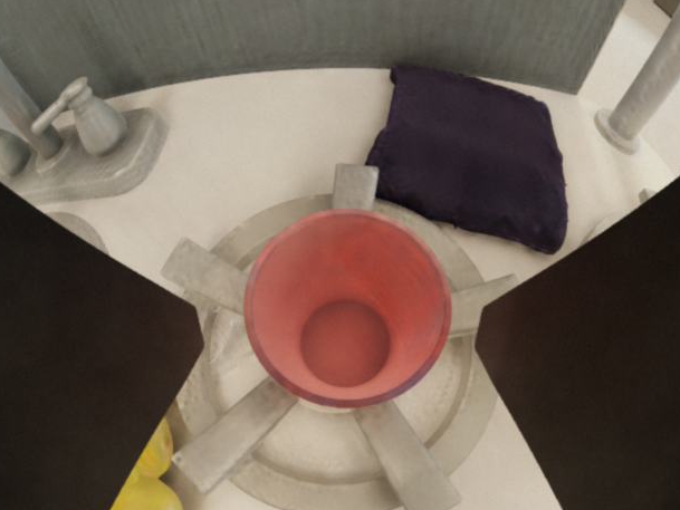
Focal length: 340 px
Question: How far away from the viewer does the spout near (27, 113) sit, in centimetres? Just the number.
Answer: 12.6

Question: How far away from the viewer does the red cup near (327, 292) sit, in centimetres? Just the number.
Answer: 11.2

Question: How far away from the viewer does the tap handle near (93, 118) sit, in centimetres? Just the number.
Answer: 14.0

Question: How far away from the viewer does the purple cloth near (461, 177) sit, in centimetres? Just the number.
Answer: 15.3

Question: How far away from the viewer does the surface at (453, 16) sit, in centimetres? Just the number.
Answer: 16.2

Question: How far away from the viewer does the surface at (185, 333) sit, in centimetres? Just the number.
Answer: 6.8

